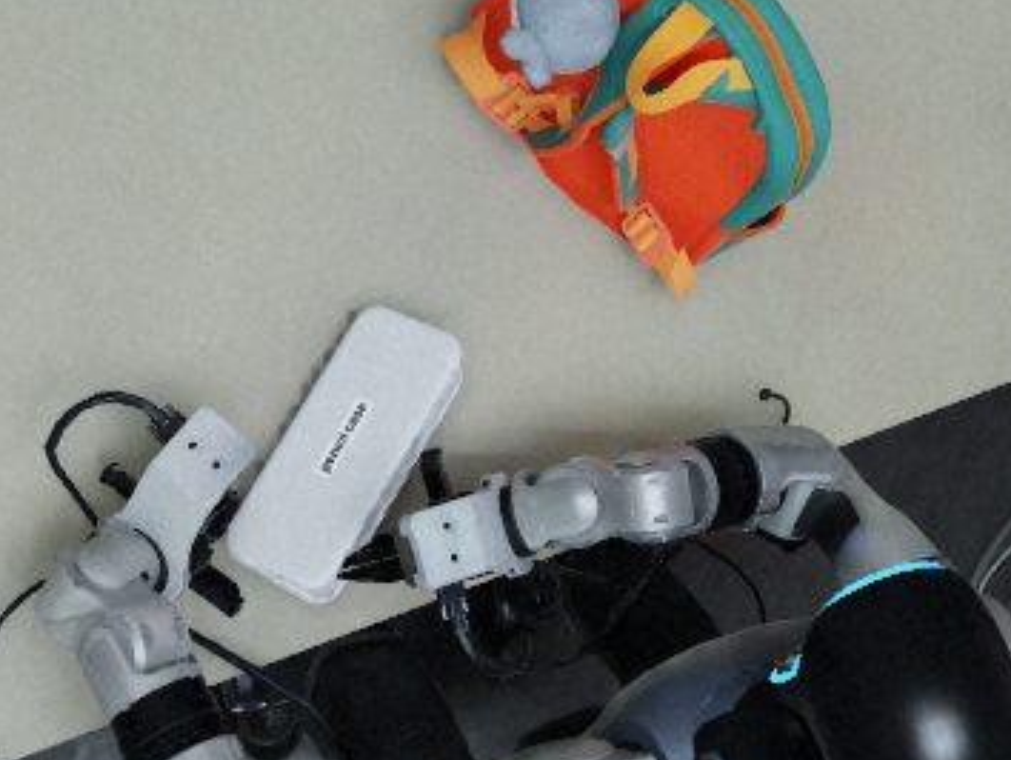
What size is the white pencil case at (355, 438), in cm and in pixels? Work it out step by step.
True size ≈ 20.5 cm
Edge pixels: (271, 579), (425, 323)
Size in pixels = √((425 - 271)² + (579 - 323)²) = 299 px
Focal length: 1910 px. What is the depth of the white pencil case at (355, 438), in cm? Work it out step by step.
Distance from the camera = focal length × true size / size in pixels = 1910 × 20.5 / 299 = 131.0 cm
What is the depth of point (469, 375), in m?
1.415
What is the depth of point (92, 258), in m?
1.340
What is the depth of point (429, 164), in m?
1.439
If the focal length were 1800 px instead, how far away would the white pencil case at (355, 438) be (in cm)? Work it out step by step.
Distance from the camera = focal length × true size / size in pixels = 1800 × 20.5 / 299 = 123.4 cm
